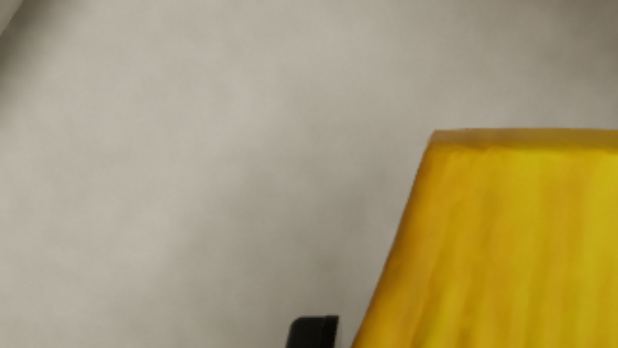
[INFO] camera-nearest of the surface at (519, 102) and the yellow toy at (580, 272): the yellow toy at (580, 272)
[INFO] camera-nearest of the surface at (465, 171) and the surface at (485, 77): the surface at (465, 171)
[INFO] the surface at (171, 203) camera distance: 24.6 cm
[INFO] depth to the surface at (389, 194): 23.6 cm
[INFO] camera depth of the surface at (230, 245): 24.6 cm
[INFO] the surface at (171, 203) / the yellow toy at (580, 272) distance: 15.3 cm
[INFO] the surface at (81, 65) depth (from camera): 24.1 cm
